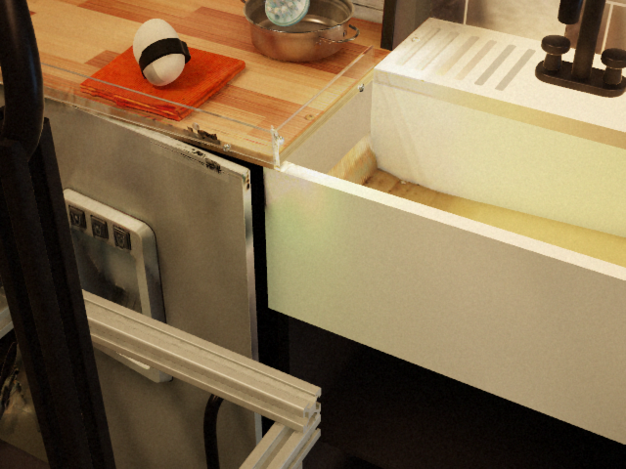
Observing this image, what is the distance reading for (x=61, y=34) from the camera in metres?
0.850

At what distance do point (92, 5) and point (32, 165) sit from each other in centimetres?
63.2

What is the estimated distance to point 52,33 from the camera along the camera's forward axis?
85.2cm

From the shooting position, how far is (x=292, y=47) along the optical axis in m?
0.794

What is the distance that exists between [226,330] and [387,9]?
30.6 cm

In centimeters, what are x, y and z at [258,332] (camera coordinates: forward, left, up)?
(97.2, 5.6, -10.1)

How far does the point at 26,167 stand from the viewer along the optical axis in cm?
30.1

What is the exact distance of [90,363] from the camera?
1.202 feet

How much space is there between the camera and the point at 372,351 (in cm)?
99.4

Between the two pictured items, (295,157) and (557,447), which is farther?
(557,447)

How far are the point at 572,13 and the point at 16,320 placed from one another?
18.46 inches

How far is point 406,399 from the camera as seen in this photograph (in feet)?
3.086

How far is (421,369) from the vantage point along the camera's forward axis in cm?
97.3

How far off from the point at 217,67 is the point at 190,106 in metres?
0.063

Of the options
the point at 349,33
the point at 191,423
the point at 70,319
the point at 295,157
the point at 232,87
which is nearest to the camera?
the point at 70,319

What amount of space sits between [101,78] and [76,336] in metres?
0.452

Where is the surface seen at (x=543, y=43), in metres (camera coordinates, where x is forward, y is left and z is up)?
(0.769, -0.187, 0.155)

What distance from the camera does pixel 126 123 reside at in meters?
0.748

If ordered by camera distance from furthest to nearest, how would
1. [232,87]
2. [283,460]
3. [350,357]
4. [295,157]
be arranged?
[350,357] > [232,87] > [295,157] > [283,460]

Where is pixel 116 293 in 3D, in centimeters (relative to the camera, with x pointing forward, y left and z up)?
(91.3, 18.9, -5.7)

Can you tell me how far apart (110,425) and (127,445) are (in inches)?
1.13

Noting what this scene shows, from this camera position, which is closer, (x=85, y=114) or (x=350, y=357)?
(x=85, y=114)

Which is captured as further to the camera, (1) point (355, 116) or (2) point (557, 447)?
(2) point (557, 447)
